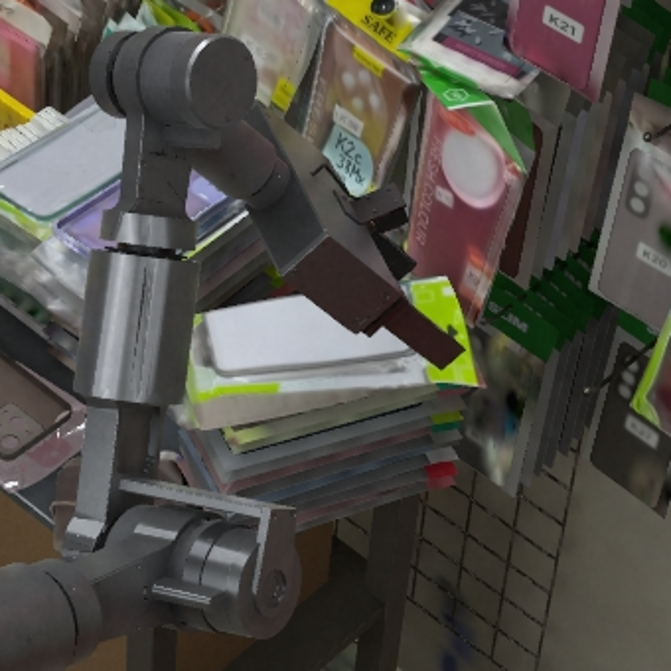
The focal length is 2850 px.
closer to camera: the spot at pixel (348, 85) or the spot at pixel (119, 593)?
the spot at pixel (119, 593)

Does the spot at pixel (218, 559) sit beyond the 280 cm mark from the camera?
no

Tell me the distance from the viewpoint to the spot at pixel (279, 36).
236 cm

